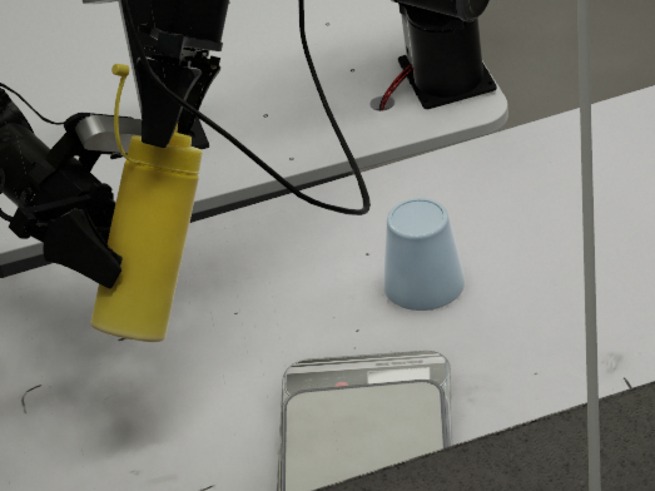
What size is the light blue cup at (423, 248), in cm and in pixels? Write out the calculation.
Actual size ≈ 10.2 cm
Edges: (423, 197), (423, 310)
Apparent size = 310 − 197 = 113 px
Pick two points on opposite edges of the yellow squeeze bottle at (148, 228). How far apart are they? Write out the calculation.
Actual size ≈ 14.3 cm
Edges: (126, 338), (161, 169)
Apparent size = √((161 − 126)² + (338 − 169)²) = 173 px
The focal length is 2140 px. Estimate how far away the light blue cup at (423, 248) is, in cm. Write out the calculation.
Distance = focal length × actual size / apparent size = 2140 × 10.2 / 113 = 193.2 cm
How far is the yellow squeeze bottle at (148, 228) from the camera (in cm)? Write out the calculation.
Distance = focal length × actual size / apparent size = 2140 × 14.3 / 173 = 176.9 cm
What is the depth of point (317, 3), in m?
2.35
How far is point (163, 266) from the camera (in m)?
1.77
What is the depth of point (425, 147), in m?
2.15
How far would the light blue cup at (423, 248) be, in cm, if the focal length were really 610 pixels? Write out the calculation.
Distance = focal length × actual size / apparent size = 610 × 10.2 / 113 = 55.1 cm
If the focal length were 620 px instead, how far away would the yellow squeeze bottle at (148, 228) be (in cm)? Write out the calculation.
Distance = focal length × actual size / apparent size = 620 × 14.3 / 173 = 51.2 cm
